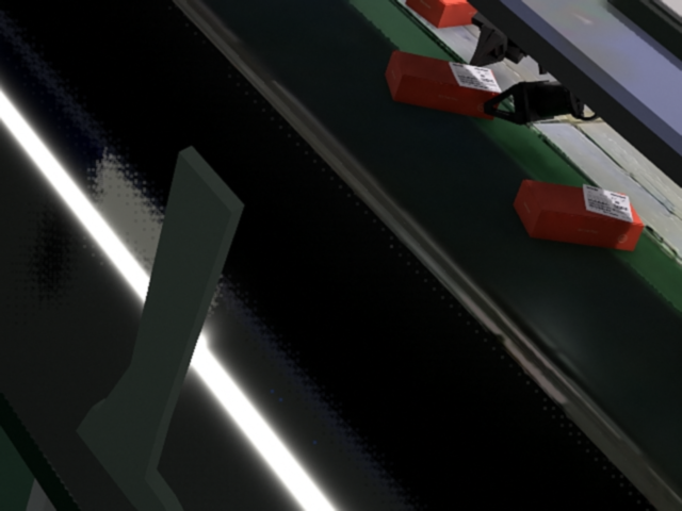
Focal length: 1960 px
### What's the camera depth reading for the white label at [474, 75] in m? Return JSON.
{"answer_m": 3.30}

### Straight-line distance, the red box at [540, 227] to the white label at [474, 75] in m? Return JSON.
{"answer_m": 0.42}

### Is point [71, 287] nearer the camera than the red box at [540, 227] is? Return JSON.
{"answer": true}

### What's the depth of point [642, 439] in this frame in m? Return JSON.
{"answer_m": 2.61}

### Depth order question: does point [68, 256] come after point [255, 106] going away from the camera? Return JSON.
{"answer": false}

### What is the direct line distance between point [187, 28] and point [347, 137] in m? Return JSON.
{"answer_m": 0.35}

